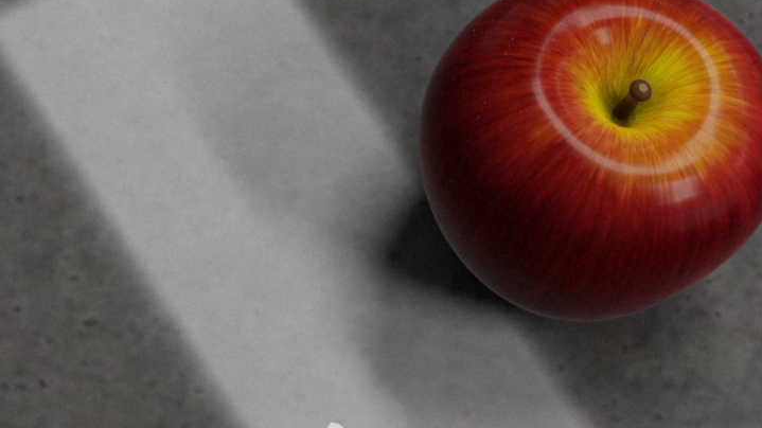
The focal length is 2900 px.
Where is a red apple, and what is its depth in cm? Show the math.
Location: (649, 229)
Opposite edges: (447, 241), (748, 40)
Apparent span = √((748 − 447)² + (241 − 40)²) = 362 px
Real span ≈ 8.4 cm
Depth = focal length × real span ÷ apparent span = 2900 × 8.4 ÷ 362 = 67.3 cm
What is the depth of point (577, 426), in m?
0.69
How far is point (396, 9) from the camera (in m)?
0.74
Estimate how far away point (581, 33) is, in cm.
65.8
